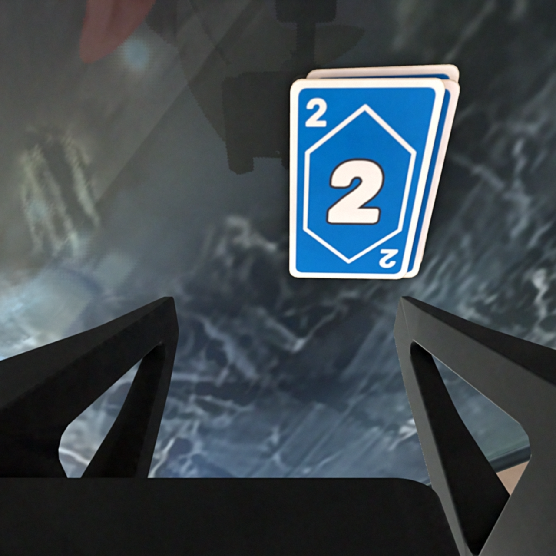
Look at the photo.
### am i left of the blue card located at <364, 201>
Yes

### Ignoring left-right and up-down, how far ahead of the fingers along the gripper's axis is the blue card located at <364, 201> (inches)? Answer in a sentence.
The approach depth from the fingertips to the blue card located at <364, 201> is about 2.4 in.

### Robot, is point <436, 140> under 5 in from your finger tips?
Yes

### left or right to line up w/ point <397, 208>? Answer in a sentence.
With the gripper as reference, point <397, 208> sits to the right.

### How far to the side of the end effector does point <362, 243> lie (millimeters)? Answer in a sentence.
The left/right gap between the gripper fingers and point <362, 243> measures 36 mm to the right.

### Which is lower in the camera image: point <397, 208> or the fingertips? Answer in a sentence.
In the camera image, the fingertips appear lower than point <397, 208>.

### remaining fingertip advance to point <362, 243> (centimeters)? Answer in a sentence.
The remaining forward travel before the fingers are even with point <362, 243> is 6.3 cm.

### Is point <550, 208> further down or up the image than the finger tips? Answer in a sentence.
Point <550, 208> is further up in the image.

